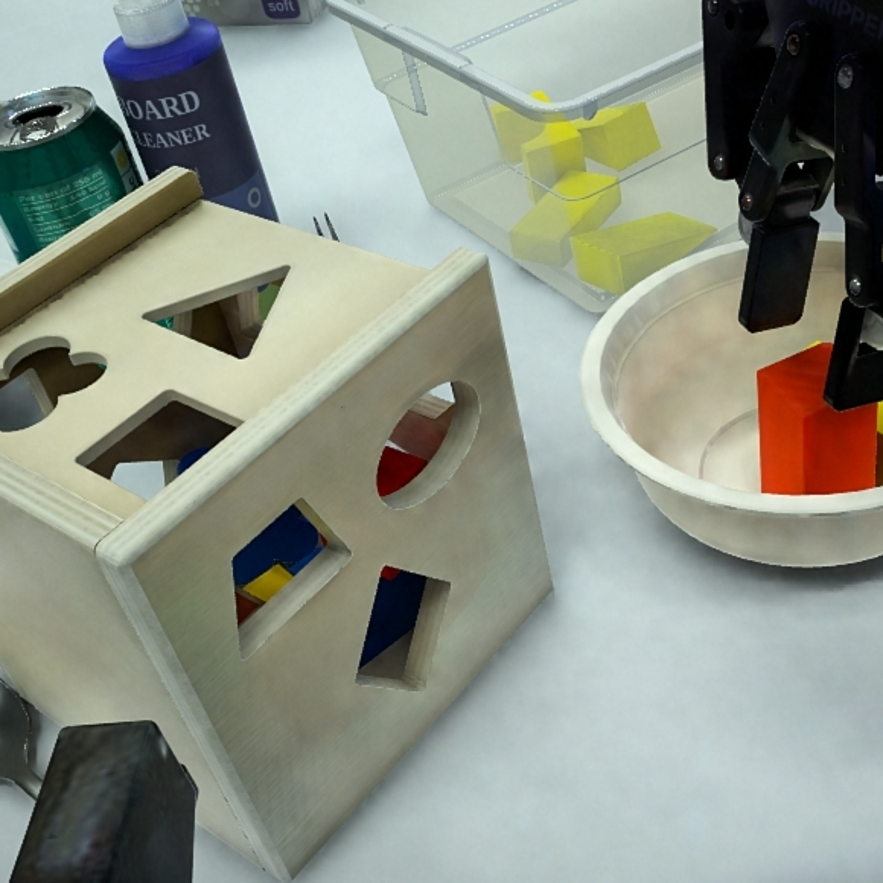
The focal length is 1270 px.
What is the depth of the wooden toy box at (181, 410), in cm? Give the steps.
Actual size ≈ 19.6 cm
Edge pixels: (19, 265), (476, 675)
Size in pixels = sqrt((476 - 19)^2 + (675 - 265)^2) = 614 px
Distance from the camera = focal length * actual size / size in pixels = 1270 * 19.6 / 614 = 40.5 cm
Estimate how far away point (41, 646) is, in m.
0.387
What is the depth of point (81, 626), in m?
0.344
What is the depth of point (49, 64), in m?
0.916
